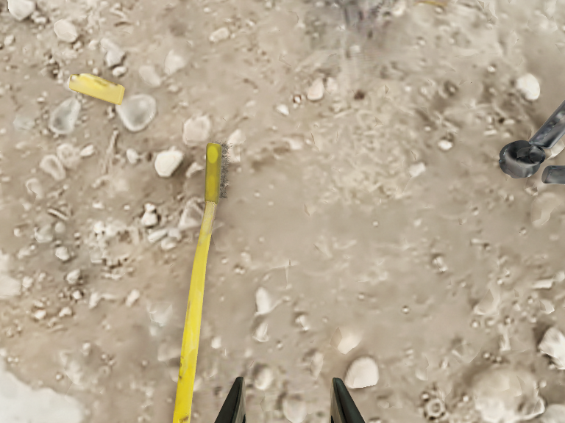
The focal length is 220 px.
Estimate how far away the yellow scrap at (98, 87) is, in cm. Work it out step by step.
Real size: about 4.7 cm
Edges: (70, 78), (123, 95)
Size in pixels = sqrt((123 - 70)^2 + (95 - 78)^2) = 56 px
Distance = focal length * real size / size in pixels = 220 * 4.7 / 56 = 18.5 cm
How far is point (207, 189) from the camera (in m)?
0.170
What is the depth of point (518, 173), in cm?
19.3
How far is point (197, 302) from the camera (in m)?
0.169
